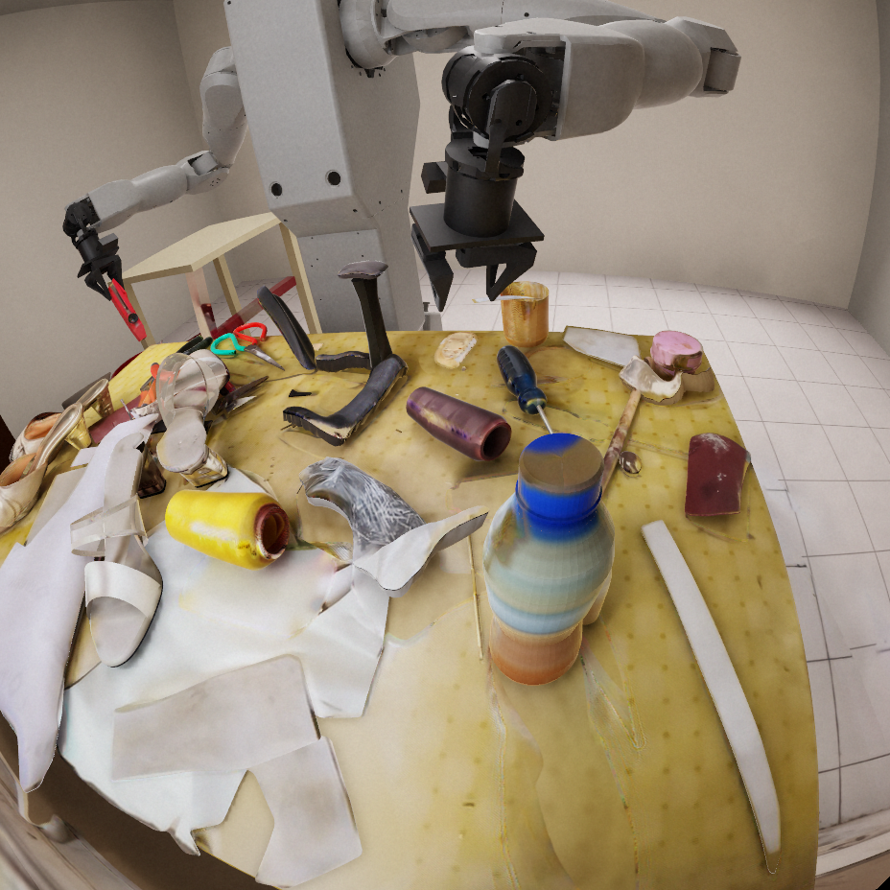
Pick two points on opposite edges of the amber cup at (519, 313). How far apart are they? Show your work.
True size ≈ 6.4 cm
Edge pixels: (501, 314), (548, 313)
Apparent size = √((548 - 501)² + (314 - 313)²) = 47 px
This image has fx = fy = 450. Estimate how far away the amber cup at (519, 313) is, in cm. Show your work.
Distance from the camera = focal length × true size / apparent size = 450 × 6.4 / 47 = 61.3 cm
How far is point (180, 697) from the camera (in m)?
0.267
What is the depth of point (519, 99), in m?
0.234
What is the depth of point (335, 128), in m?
0.579
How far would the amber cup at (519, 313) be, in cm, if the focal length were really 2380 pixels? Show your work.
Distance from the camera = focal length × true size / apparent size = 2380 × 6.4 / 47 = 324.1 cm
